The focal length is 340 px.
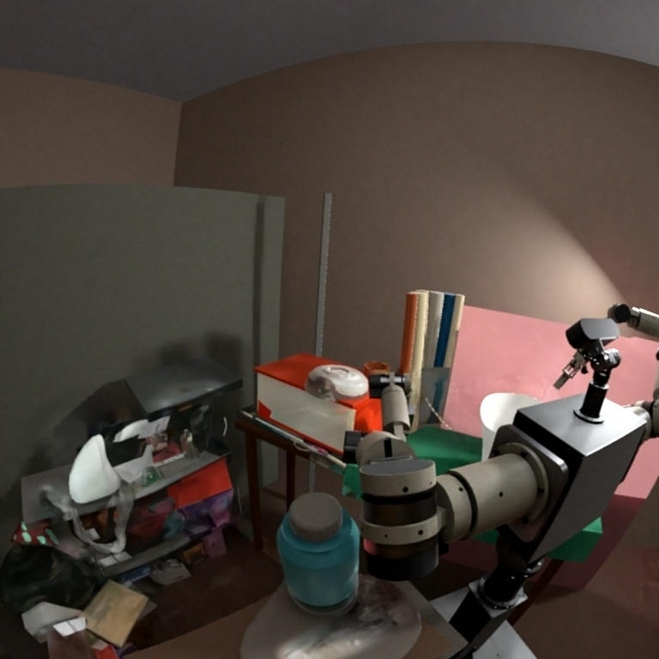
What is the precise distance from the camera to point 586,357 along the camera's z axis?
500 mm

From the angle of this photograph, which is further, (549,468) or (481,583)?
(481,583)

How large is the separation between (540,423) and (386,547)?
344 millimetres

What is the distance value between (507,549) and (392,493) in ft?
1.62

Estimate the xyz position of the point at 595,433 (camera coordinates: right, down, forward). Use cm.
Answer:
(47.3, 18.6, 46.2)

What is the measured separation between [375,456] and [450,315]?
0.89 meters

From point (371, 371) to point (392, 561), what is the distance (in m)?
0.85

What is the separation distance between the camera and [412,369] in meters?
1.20

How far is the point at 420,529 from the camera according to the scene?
0.38 m

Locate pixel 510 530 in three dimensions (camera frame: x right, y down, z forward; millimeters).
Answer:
(362, 404, 538)

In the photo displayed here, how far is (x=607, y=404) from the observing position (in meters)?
0.57

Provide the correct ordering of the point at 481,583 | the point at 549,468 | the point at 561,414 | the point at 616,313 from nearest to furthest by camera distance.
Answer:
the point at 549,468, the point at 561,414, the point at 481,583, the point at 616,313

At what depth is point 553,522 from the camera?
0.44 meters

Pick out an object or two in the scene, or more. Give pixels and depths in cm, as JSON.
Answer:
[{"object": "long orange cylinder", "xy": [407, 365], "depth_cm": 117.0}, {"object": "teal container", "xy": [334, 576], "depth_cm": 44.6}]

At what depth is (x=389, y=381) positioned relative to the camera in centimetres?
92.9

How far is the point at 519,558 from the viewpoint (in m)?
0.56

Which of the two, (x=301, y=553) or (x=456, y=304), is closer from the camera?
(x=301, y=553)

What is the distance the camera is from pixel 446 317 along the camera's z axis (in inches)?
50.67
